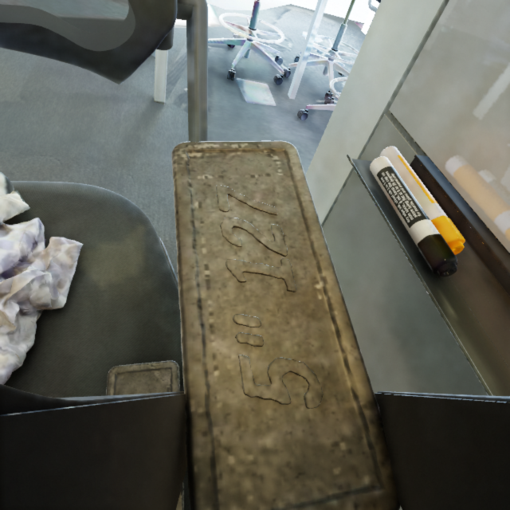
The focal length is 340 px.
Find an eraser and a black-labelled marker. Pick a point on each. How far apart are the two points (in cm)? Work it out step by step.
Eraser: pixel (266, 256), depth ≈ 11.2 cm
Black-labelled marker: pixel (394, 188), depth ≈ 26.9 cm
Gap in the image plane ≈ 11.8 cm
Depth gap = 26.9 - 11.2 = 15.7 cm
Straight-line distance = sqrt(gap in the image plane^2 + depth gap^2) = sqrt(11.8^2 + 15.7^2) = 19.6 cm
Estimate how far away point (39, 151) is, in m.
1.52
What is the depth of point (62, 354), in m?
0.28
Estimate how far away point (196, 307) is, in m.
0.10
